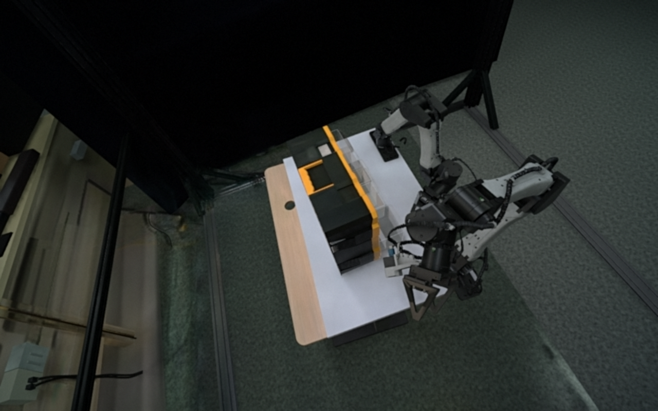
1. Answer this for the image: the point at (90, 335) closer to the camera than the point at (643, 380)?
Yes
2. Which is the more distant of the point at (398, 85) and the point at (495, 165)? Tell me briefly.
Farther: the point at (398, 85)
3. From this vantage point, how far off is the point at (376, 247)? I need it in inches. A rough figure will do. Answer in a sentence.
I'd estimate 35 in.
4. The point at (272, 352) — depth? I need it in inches. A rough figure will do. Tell me briefly.
Depth: 56 in.
5. Measure the point at (398, 85) to the point at (495, 165), straight line. I need it in inches. A rough figure will do. Answer in a sentence.
It's about 37 in.
6. Estimate depth: the point at (433, 230). I need it in inches. A rough figure will do. Tell me briefly.
20 in or so.
7. Not the pixel distance, the real one: how far is the point at (643, 380) from the point at (433, 230)? I need it in inches. A rough figure will do. Tell me briefly.
~56 in
8. I want to know how far the point at (376, 247) is from the point at (272, 352). I need it in inches. A rough figure will do. Tell me briefly.
About 36 in apart.
